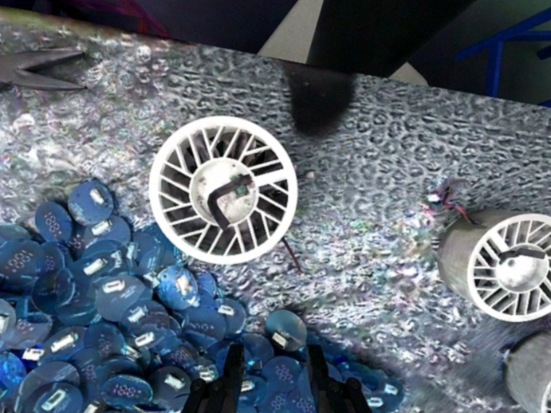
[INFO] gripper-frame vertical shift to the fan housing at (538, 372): down 3.3 centimeters
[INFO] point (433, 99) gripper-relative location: right 11.5 centimeters, up 16.8 centimeters and forward 3.8 centimeters
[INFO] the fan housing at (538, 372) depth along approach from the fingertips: 1.8 centimeters
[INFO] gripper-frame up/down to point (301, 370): down 3.9 centimeters
